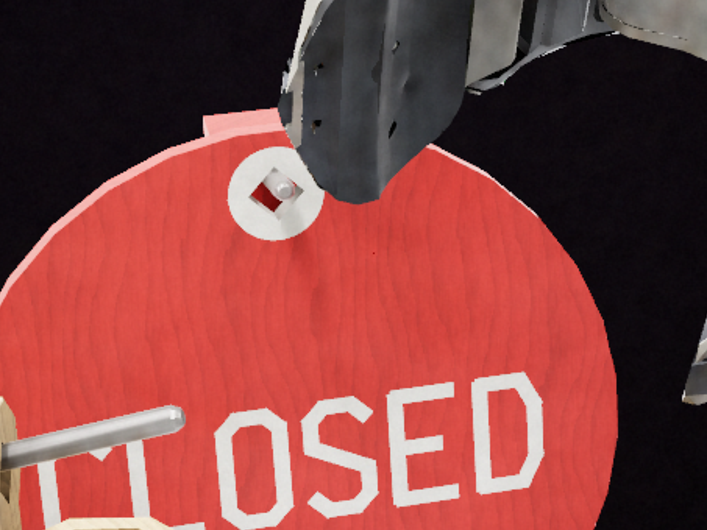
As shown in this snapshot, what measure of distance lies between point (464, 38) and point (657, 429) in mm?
1398

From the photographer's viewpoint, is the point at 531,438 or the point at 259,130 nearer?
the point at 259,130

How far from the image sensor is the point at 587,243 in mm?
1664

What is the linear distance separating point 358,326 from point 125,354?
0.194 ft

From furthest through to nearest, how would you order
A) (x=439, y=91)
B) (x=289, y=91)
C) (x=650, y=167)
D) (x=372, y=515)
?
(x=650, y=167) > (x=372, y=515) > (x=439, y=91) > (x=289, y=91)

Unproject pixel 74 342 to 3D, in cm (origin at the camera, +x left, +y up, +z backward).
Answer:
(6.9, -1.9, -53.6)

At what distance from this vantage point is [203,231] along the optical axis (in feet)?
1.75

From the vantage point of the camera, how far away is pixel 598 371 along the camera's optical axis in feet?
1.87

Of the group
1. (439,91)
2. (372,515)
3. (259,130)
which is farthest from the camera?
(372,515)

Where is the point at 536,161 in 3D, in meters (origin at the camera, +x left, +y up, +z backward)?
(-0.136, 0.077, -1.625)

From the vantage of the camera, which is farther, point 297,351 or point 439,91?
point 297,351

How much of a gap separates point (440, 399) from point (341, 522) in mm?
42

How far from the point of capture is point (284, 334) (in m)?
0.55

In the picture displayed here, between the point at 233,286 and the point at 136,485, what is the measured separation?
58 millimetres

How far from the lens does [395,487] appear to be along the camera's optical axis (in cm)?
56.8

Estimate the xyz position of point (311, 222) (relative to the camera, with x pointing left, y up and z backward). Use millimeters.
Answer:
(10, 11, -539)

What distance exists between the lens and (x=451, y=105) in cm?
37.6

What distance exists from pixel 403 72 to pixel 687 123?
1304 mm

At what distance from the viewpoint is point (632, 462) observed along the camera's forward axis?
5.718 feet

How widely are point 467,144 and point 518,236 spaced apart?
1.05 m

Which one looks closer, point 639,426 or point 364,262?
point 364,262

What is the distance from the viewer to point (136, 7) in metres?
1.50

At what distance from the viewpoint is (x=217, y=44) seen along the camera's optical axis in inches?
59.49
